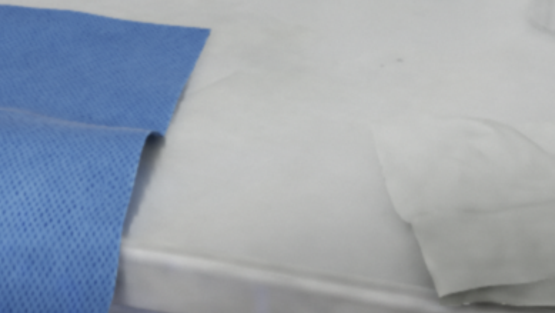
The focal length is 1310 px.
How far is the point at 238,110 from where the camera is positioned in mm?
859

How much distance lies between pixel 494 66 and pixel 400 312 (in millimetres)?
333

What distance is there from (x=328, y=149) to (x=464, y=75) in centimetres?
16.8

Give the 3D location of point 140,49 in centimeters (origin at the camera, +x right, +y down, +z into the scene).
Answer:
(-9.7, -7.6, 93.8)

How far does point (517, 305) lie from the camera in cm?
65.3

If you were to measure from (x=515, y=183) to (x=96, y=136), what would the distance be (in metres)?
0.24

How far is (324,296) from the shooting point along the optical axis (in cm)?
67.9

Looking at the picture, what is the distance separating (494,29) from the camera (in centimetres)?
102.5

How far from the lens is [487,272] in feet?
2.17

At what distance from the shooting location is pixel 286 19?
1.02 m

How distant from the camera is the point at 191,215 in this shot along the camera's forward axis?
2.395ft

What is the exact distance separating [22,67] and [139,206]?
0.20 m

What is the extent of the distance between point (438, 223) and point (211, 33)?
1.095 ft

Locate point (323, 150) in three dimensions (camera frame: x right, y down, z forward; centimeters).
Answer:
(2.8, -0.4, 81.3)

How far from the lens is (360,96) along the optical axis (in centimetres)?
89.1

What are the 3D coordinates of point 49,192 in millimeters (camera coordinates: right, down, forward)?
(-124, 19, 719)

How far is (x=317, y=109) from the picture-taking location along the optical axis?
86.8 cm
